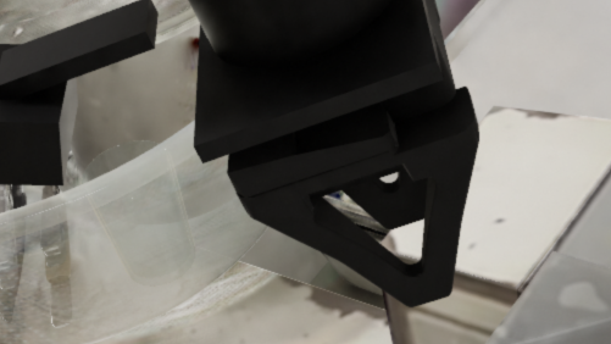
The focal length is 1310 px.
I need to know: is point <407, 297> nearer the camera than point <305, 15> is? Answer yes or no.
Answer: No.
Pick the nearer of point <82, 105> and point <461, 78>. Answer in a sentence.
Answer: Point <82, 105> and point <461, 78> differ in depth, and the closer of them is point <82, 105>.
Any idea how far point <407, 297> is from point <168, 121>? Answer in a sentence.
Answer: Measured in 3D, the distance from point <407, 297> to point <168, 121> is 531 millimetres.
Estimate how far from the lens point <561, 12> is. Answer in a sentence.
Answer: In camera coordinates, point <561, 12> has a depth of 1279 millimetres.
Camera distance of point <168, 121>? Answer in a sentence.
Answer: The depth of point <168, 121> is 913 millimetres.
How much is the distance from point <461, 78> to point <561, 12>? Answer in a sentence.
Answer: A straight line from point <461, 78> to point <561, 12> would be 130 millimetres long.
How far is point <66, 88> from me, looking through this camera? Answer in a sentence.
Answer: By my estimate, point <66, 88> is 379 millimetres from the camera.
